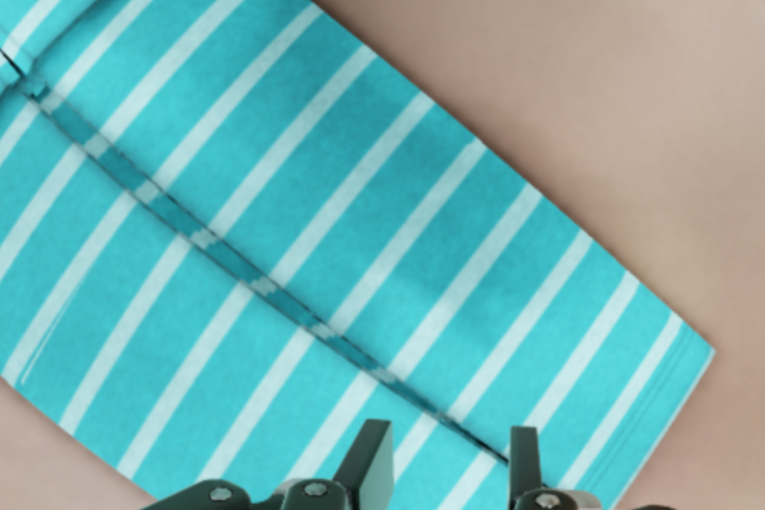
**How far must the end effector travel sideways and vertically to aim directly at the surface at (100,351), in centimeters?**
12.3 to the left, then 1.7 up

**How do I reposition the tool tip sideways and up or down so it's aimed at the surface at (547,101), in centimeters?**
2.9 to the right, then 10.0 up

**What's the forward offset of the surface at (547,101) from the fingertips along the tool axis, in centimeters?**
9.5

**What depth does the camera see the surface at (100,351) at, in centimeters?**
18.9

